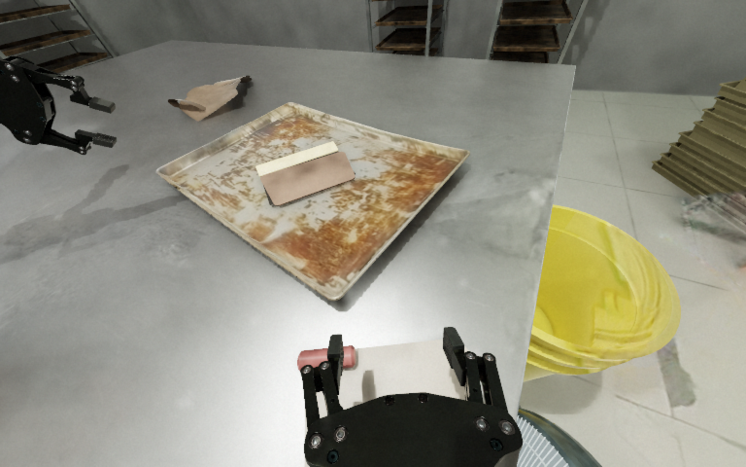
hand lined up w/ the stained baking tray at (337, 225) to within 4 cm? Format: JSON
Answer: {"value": false}
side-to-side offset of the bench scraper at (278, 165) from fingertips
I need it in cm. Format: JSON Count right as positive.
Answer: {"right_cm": -17.2}
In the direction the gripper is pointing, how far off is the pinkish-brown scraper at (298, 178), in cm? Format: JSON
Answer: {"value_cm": 28.7}
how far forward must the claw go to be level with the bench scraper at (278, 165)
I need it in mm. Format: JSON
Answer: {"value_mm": 319}
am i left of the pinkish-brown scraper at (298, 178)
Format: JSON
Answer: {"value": false}
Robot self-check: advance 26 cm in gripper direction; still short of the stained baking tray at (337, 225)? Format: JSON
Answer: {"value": false}
